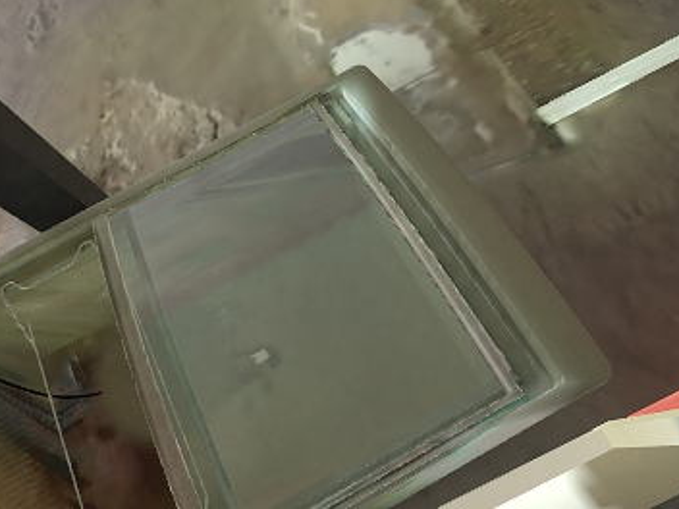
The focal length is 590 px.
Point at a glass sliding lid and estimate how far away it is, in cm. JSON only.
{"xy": [361, 143], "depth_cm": 103.2}
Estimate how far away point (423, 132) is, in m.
0.998
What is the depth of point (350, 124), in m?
1.068
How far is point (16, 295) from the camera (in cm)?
116.9
